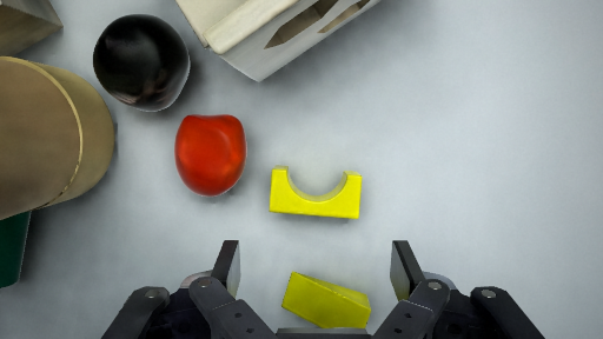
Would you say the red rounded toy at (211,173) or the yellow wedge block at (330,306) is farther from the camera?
the yellow wedge block
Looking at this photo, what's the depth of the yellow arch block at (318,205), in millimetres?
around 282 mm
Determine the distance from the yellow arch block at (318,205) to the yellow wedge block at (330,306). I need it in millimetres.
around 80 mm
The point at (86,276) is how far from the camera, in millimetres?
around 324 mm
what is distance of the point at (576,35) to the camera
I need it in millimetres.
around 294 mm
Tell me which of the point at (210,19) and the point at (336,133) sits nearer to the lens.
the point at (210,19)
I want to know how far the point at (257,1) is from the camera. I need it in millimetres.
around 157 mm
